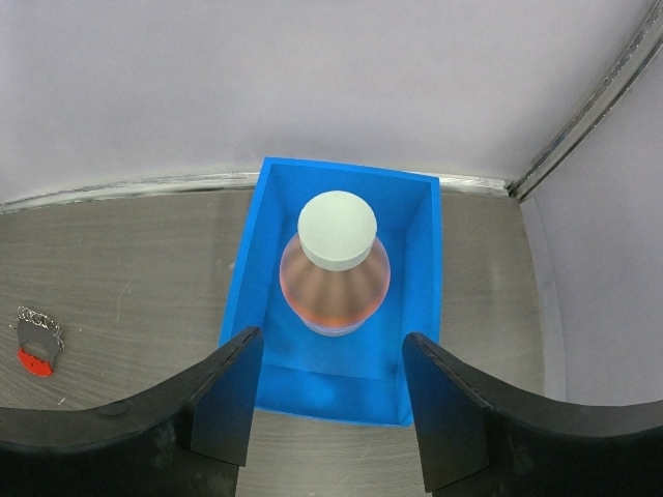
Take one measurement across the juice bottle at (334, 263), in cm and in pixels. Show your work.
Physical size ≈ 7.1 cm
Endpoints: (288, 243), (388, 286)
Size in the image = √((388 - 288)² + (286 - 243)²) = 109 px
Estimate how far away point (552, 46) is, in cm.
17.7
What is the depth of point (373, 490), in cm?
23.9
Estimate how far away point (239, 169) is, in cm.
40.2
